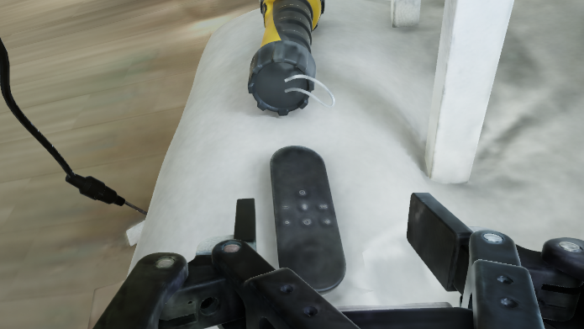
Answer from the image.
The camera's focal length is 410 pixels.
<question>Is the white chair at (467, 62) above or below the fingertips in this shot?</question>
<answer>above</answer>
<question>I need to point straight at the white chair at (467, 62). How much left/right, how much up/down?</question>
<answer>right 100 millimetres; up 53 millimetres</answer>
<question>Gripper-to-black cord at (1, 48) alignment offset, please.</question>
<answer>left 261 millimetres; up 54 millimetres</answer>
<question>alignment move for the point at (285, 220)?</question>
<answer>left 11 millimetres; down 35 millimetres</answer>
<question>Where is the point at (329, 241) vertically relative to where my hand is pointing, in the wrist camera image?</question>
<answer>down 43 millimetres</answer>
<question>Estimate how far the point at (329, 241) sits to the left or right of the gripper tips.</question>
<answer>right 13 millimetres</answer>
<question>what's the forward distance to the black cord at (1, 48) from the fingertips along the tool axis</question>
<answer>254 millimetres</answer>
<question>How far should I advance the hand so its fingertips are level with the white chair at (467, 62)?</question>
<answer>95 millimetres</answer>
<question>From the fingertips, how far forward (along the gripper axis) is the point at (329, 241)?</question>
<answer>52 millimetres</answer>
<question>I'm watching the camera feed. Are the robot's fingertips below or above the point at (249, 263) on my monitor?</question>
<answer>above</answer>
